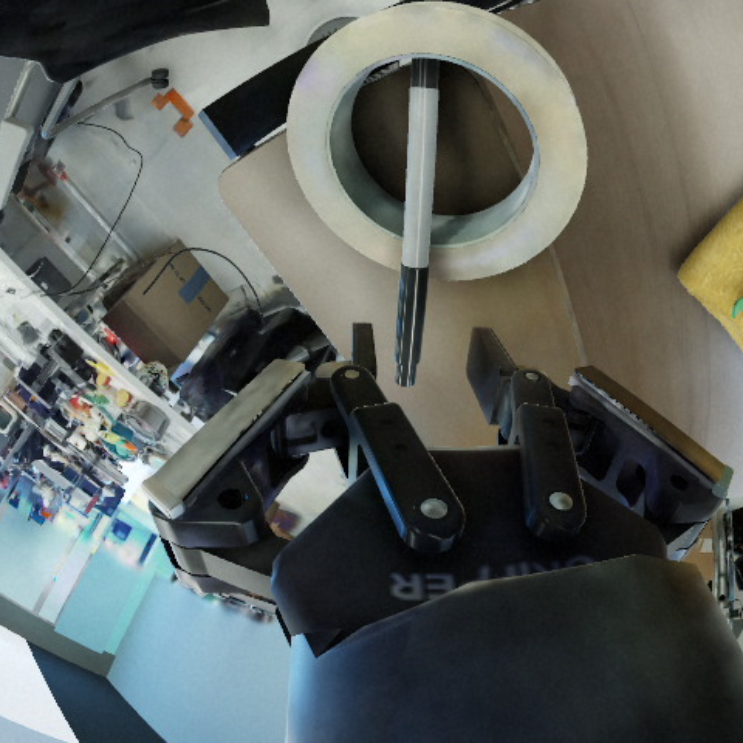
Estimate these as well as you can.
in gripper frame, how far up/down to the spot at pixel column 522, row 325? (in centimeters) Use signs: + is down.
1.2
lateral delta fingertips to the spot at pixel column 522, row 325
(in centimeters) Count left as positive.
-6.3
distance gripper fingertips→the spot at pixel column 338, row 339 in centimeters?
11.6
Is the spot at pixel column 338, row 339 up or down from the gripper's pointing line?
down
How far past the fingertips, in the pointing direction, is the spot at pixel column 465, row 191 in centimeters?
3.6
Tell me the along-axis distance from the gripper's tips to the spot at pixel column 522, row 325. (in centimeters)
4.9
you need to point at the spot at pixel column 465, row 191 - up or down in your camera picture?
up
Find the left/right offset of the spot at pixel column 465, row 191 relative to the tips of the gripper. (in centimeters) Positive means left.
-2.2
